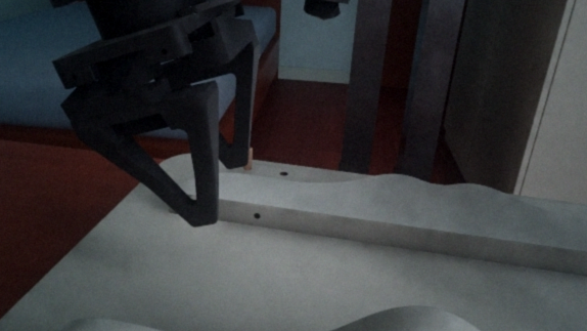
As the crow flies, the wavy panel at [364, 214] to the point at [71, 134] is 1.532 m.
As the crow flies, the point at [252, 225] to the point at [97, 127] is 0.165 m.
As the crow flies, the point at [276, 209] to the point at [116, 224] is 0.115 m.
